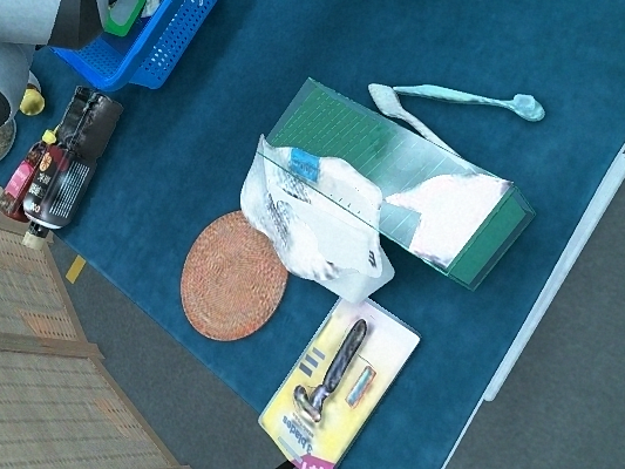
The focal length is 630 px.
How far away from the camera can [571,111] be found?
61.2 centimetres

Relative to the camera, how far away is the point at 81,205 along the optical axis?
3.047ft

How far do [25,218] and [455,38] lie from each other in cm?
67.1

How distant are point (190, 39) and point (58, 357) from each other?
44.32 inches

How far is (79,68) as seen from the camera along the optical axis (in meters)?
0.85

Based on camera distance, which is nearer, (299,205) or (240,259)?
(299,205)

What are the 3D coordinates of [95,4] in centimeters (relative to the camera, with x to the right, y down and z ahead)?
(-21.4, -22.8, 62.4)

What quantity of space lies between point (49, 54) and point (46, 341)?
0.91 meters

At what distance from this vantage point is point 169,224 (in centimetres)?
83.4

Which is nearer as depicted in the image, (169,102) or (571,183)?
(571,183)

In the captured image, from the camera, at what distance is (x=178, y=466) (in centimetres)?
157.0

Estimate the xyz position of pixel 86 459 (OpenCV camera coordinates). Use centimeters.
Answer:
(-49.5, 49.1, 138.2)

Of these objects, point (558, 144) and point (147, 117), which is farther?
point (147, 117)

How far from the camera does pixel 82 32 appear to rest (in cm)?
62.9

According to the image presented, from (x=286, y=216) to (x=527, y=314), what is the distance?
25.8 cm

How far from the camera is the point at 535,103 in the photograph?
622 mm

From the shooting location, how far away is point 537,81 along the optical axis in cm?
63.6

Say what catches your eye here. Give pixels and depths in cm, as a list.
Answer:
- white plastic packet [353, 276]: 63.0 cm
- yellow razor package [341, 376]: 64.2 cm
- pale utensil [520, 104]: 62.1 cm
- dark drink bottle [54, 194]: 88.5 cm
